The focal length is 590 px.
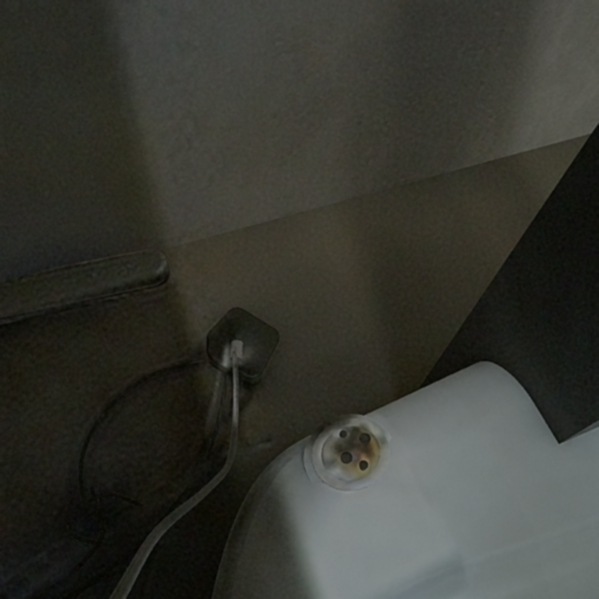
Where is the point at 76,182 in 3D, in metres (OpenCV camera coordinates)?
(-0.303, -0.159, 0.800)

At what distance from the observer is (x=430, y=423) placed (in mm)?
499

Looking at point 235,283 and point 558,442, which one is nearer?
point 558,442

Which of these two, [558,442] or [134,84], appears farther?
[134,84]

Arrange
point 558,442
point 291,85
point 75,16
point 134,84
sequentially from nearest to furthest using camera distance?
1. point 558,442
2. point 75,16
3. point 134,84
4. point 291,85

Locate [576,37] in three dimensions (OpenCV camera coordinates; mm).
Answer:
(435, -412, 929)

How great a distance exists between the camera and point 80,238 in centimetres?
89.6

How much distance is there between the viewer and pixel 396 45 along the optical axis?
80.6cm

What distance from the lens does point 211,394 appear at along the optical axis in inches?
34.49

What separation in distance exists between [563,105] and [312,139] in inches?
19.78

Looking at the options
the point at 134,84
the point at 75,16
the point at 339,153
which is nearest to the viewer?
the point at 75,16

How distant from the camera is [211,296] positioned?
0.956 m

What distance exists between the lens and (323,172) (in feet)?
3.211

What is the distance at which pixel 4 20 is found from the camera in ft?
1.935

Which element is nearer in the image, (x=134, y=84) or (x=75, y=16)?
(x=75, y=16)

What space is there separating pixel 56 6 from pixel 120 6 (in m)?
0.063

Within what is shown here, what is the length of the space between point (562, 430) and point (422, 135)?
637mm

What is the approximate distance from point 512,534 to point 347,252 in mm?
622

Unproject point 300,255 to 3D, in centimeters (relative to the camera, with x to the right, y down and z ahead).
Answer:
(0.2, -7.6, 100.5)

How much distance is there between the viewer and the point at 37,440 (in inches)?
32.61

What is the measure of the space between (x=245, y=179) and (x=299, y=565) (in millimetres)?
625

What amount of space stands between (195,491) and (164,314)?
280mm

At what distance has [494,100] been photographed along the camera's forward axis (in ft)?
3.234
